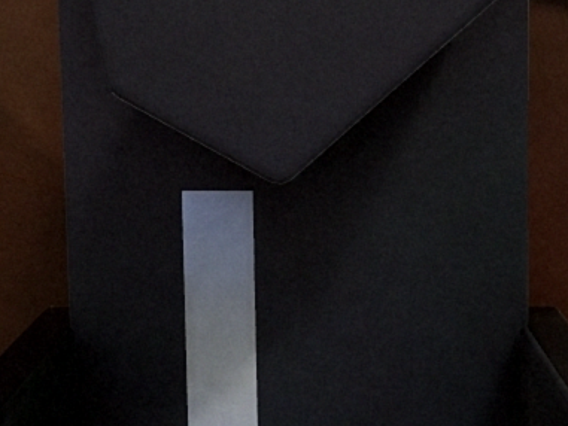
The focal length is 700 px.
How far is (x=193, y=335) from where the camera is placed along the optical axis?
9.3 cm

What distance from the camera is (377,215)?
90mm

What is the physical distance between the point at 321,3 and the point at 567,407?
50 mm

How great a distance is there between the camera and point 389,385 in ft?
0.304

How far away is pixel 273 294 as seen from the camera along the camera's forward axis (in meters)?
0.092

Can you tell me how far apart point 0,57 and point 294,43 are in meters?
0.110

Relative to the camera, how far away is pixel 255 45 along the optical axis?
2.18 inches

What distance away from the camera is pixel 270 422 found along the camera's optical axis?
0.094m

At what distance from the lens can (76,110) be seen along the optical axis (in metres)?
0.091

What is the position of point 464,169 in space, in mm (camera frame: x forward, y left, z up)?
(89, -24, 6)

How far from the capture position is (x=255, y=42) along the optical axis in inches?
2.18

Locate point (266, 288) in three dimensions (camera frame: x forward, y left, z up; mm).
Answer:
(92, 2, -10)

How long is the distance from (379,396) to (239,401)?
0.061ft

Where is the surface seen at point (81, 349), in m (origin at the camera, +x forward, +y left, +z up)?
(0.094, 0.026, -0.018)

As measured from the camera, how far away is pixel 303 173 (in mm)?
90
